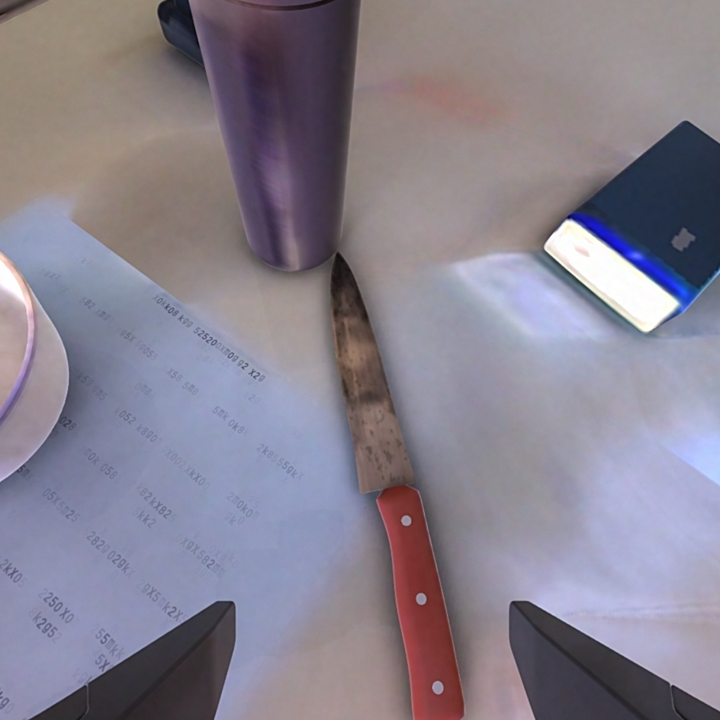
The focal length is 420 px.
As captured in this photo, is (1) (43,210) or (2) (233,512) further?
(1) (43,210)

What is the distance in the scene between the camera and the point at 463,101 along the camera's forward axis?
1.153 feet

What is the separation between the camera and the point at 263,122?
17.3cm

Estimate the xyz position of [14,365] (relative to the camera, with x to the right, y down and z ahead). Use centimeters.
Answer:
(-18.6, 0.3, 22.6)

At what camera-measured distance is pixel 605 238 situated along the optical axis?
0.868ft

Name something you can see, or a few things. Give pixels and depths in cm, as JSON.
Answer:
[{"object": "purple thermos flask", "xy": [265, 99], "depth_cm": 16.3}, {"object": "dark rectangular box", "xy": [692, 180], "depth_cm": 29.1}]

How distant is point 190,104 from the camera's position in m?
0.322

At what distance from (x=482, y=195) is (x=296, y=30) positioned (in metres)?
0.208

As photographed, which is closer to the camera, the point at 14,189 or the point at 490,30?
the point at 14,189

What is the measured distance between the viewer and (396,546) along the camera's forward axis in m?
0.208

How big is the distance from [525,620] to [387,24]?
0.460 metres

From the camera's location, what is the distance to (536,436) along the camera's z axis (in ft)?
0.822

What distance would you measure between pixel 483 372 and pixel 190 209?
0.222 metres

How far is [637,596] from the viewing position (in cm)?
22.3

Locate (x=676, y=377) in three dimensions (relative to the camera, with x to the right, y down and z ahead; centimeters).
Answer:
(20.4, 1.2, 27.4)

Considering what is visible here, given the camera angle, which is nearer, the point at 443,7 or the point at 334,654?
the point at 334,654

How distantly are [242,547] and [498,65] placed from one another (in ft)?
1.408

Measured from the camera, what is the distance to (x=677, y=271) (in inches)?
10.24
